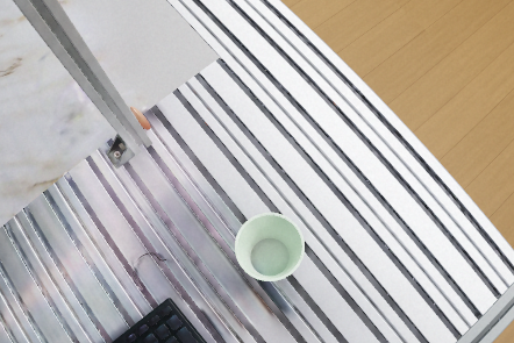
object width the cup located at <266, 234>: 7.8 cm
